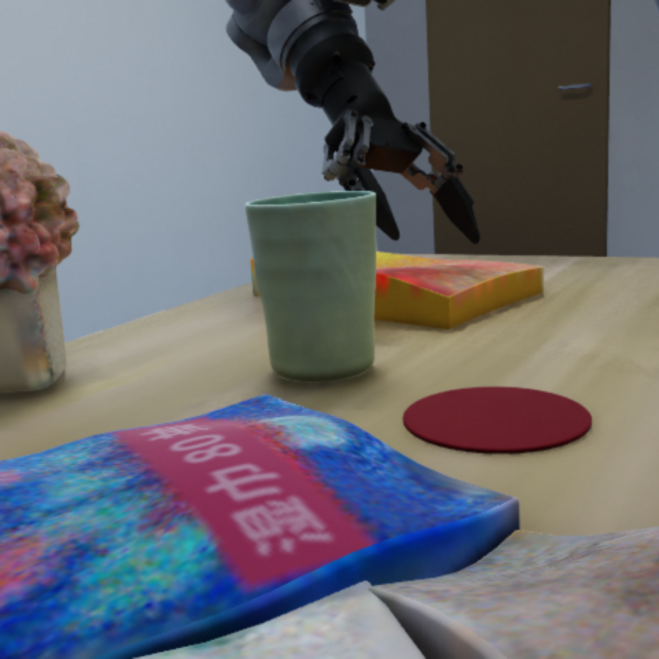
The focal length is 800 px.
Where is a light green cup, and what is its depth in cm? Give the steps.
Location: (326, 283)
Endpoints: (258, 292), (376, 282)
Size in the image = sqrt((376 - 258)^2 + (292 - 282)^2) = 118 px
Actual size ≈ 7.2 cm
Distance = focal length * actual size / size in the image = 800 * 7.2 / 118 = 48.8 cm
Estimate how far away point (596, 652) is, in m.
0.18
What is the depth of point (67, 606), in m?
0.21
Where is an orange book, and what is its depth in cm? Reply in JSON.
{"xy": [445, 287], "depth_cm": 59.8}
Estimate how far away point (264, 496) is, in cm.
26.4
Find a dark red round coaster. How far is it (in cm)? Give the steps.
Location: (434, 422)
Endpoints: (402, 420), (591, 420)
Size in the image = 591 - 402 = 189 px
Actual size ≈ 9.0 cm
Distance = focal length * actual size / size in the image = 800 * 9.0 / 189 = 38.1 cm
